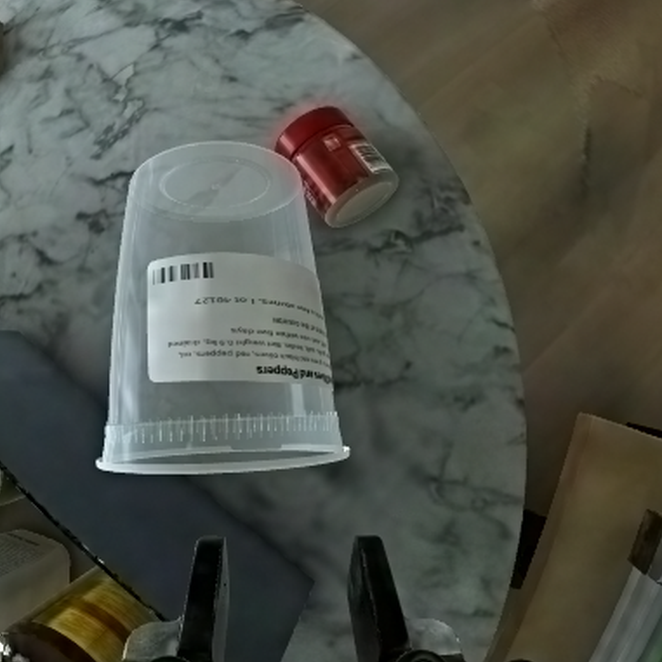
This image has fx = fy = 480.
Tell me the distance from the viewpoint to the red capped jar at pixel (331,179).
0.226 m
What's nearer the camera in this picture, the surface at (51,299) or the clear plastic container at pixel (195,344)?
The clear plastic container at pixel (195,344)
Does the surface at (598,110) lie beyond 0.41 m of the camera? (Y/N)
Y
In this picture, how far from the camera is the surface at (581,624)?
0.255 m
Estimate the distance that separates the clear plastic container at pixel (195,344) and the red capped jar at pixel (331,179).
0.110 m
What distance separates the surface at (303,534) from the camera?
0.255 m
